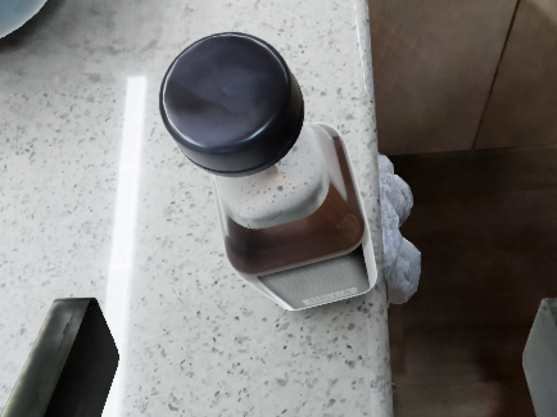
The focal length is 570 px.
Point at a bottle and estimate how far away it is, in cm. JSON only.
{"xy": [281, 250], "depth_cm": 23.2}
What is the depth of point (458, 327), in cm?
116.8
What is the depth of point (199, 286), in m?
0.367
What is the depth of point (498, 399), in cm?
111.7
